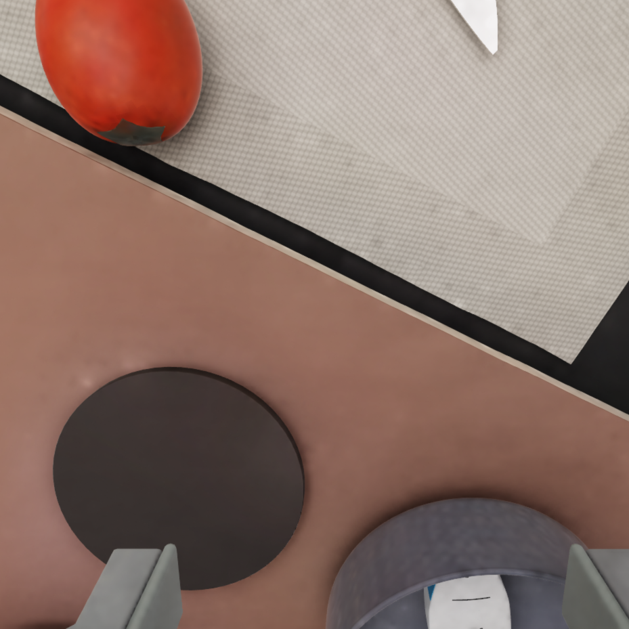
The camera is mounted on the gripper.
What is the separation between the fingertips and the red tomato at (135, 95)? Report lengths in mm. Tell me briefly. The gap is 146 millimetres.
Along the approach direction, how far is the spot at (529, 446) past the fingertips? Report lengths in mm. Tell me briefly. Roughly 84 millimetres.
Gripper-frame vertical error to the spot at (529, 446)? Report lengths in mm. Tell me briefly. Move 24 millimetres down.
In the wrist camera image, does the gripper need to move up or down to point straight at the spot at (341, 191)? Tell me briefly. Up, toward the spot at (341, 191).
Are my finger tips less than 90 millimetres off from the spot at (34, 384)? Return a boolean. False
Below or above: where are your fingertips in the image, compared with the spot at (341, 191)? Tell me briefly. In the image, the fingertips are below the spot at (341, 191).
